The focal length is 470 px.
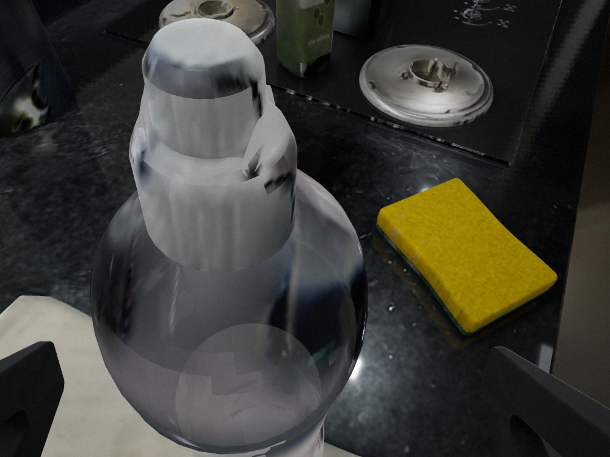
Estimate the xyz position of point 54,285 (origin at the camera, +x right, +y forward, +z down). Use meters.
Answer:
(-0.174, 0.322, 0.039)

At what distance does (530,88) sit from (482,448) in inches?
14.66

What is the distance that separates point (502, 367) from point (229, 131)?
7.7 cm

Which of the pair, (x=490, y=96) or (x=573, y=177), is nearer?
(x=573, y=177)

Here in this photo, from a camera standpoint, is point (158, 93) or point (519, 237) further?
point (519, 237)

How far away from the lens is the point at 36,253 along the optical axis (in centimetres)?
33.8

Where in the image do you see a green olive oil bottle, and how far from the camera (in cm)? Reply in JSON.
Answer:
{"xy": [311, 18], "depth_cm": 42.8}

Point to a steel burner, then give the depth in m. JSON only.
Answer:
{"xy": [423, 98], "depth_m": 0.448}

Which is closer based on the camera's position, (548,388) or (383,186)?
(548,388)

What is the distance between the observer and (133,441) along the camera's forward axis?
0.840ft

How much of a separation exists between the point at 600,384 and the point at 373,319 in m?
1.243

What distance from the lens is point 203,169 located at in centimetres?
7.2

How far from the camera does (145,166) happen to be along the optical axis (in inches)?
2.92

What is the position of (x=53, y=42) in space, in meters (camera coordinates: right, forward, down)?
(-0.277, 0.512, -0.205)

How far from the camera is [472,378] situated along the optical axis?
29.2cm

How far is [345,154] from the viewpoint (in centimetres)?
41.6

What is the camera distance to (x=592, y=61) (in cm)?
52.9

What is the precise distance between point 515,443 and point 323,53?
43.3 cm

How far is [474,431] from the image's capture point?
27.2cm
